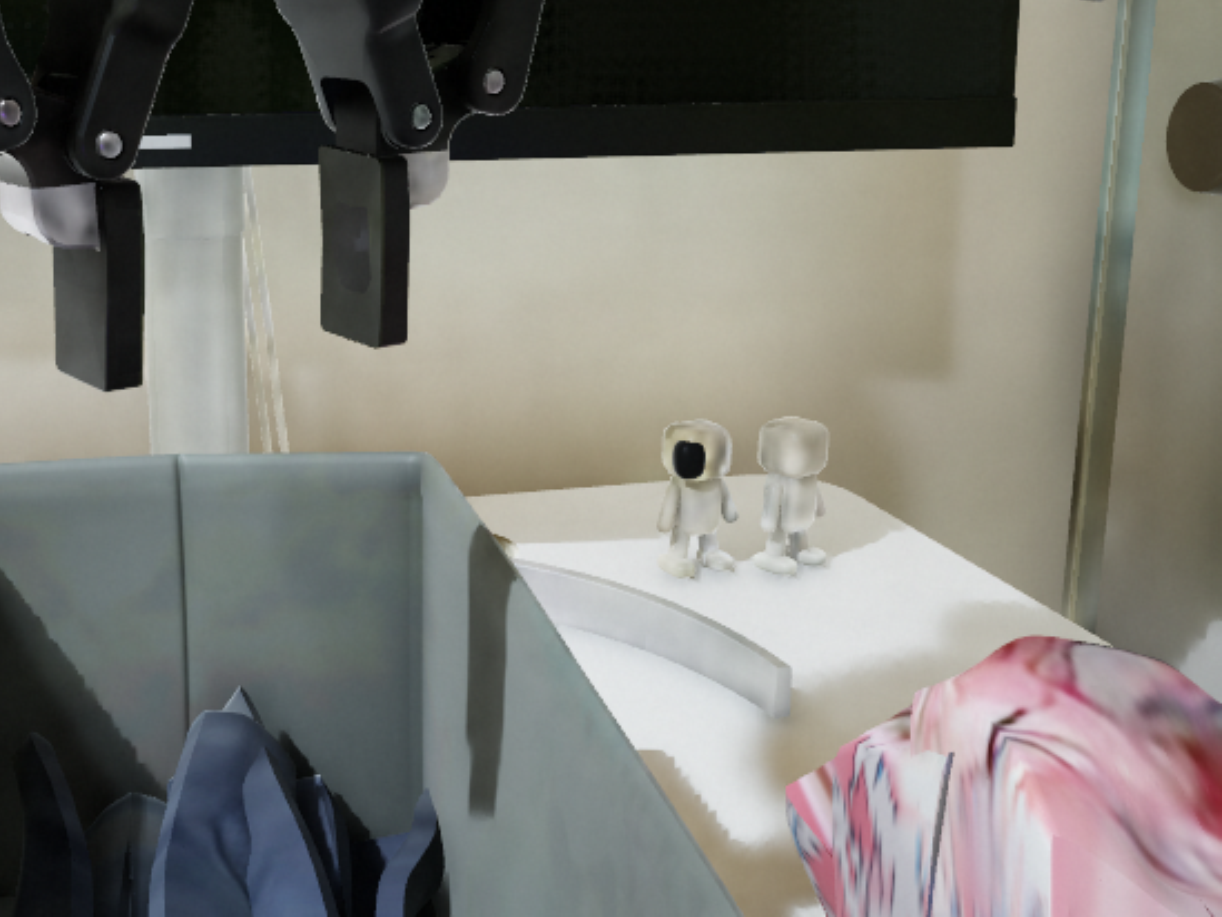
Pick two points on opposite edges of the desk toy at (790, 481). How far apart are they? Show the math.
Actual span ≈ 6.8 cm
Edges: (788, 573), (792, 416)
Span in the image = √((792 - 788)² + (573 - 416)²) = 157 px
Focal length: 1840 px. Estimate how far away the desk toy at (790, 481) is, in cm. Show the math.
Distance = focal length × actual span / span in the image = 1840 × 6.8 / 157 = 79.7 cm
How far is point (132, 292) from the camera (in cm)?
32.6
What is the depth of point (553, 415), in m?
0.940
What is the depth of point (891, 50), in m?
0.658
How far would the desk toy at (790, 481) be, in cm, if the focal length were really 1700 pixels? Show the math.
Distance = focal length × actual span / span in the image = 1700 × 6.8 / 157 = 73.6 cm
